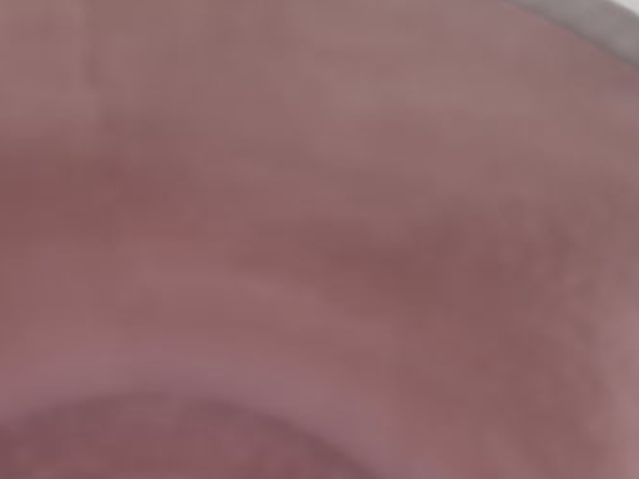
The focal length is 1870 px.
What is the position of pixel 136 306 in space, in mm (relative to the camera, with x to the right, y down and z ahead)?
(-12, 4, 121)

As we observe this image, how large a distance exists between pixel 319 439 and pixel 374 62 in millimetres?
66

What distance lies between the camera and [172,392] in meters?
0.141

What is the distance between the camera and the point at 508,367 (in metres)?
0.106

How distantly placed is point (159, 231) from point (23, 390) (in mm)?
33

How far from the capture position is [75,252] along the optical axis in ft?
0.362

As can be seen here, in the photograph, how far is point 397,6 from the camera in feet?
0.247

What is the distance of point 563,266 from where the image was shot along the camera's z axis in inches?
3.55

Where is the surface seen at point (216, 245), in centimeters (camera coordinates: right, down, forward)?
(-0.6, 0.0, 10.9)

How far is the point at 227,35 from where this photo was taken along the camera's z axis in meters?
0.081

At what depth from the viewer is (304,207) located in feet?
0.327

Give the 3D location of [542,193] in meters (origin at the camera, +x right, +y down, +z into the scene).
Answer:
(0.010, -0.002, 0.085)

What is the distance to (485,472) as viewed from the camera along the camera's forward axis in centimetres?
12.3

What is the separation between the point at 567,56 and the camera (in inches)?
2.88
